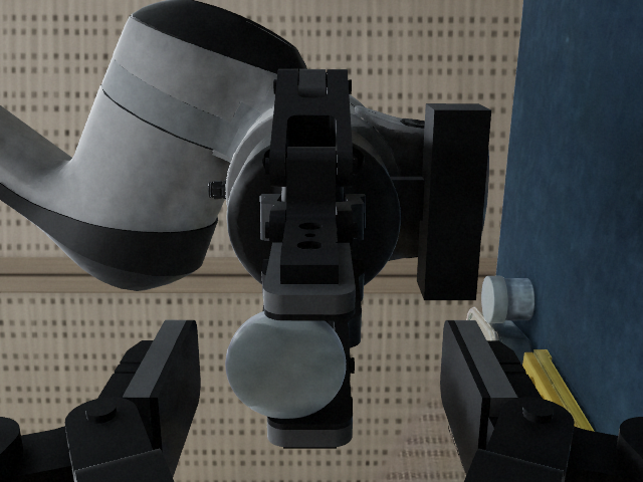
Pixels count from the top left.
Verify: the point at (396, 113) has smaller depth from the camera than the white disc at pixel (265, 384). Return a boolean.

False

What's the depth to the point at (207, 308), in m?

1.128 m.

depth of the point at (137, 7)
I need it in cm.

110.8 cm.

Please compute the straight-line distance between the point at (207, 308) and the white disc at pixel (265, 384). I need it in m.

0.987 m.

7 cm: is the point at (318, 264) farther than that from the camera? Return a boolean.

True

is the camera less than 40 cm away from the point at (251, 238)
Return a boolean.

True

